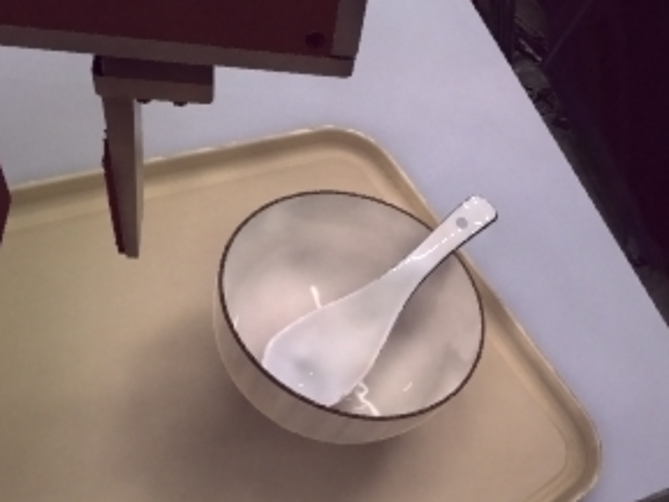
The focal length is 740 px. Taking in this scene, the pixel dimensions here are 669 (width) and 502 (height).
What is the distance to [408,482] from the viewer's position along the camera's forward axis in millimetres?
346

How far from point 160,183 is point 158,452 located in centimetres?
14.8

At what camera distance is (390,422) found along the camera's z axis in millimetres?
289

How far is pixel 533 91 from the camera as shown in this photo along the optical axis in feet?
5.615

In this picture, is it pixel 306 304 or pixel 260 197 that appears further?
pixel 260 197

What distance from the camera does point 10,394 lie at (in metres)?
0.325

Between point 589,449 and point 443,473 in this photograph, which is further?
point 589,449

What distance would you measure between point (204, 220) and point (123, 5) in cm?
24.8

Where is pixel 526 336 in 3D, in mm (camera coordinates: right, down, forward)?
(109, 49, 406)

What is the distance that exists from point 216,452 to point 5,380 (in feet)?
0.287

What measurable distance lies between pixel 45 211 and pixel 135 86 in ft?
0.721

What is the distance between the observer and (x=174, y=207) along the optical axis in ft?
1.331

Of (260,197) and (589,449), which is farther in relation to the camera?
(260,197)

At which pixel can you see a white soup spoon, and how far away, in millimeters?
[359, 334], 352 millimeters

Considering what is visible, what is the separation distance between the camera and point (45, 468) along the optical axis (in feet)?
1.020

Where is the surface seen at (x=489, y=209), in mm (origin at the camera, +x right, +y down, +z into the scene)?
(77, -21, 357)

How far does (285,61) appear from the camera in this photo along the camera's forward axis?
173 millimetres

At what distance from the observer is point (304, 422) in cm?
29.3
